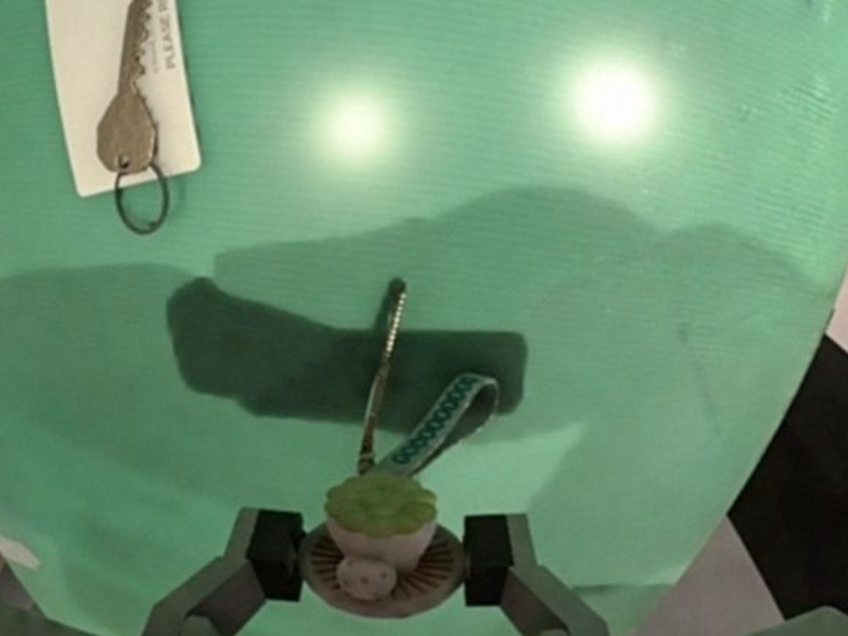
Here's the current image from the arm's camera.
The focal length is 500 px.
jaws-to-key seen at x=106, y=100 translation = left 3.8 inches, then up 4.0 inches, then forward 2.8 inches
